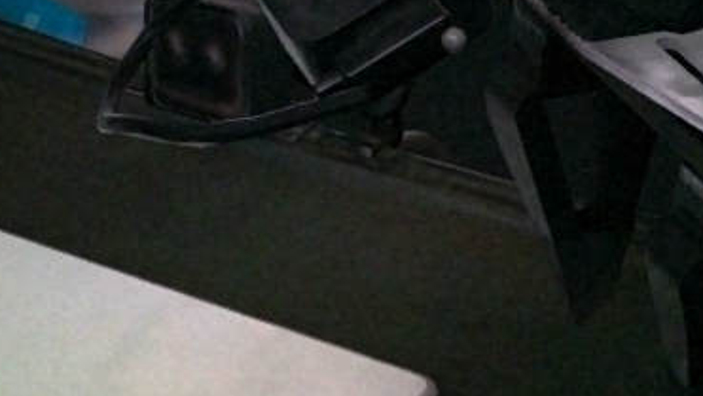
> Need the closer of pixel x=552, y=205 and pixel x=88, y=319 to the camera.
Pixel x=552, y=205.
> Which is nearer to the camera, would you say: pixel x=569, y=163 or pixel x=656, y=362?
Pixel x=656, y=362.
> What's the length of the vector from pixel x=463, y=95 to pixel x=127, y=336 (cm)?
56.8 cm.
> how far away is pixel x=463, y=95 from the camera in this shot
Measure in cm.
139.1 cm.
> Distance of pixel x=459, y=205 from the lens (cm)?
91.1 cm.
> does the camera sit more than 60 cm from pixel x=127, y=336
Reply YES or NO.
YES.
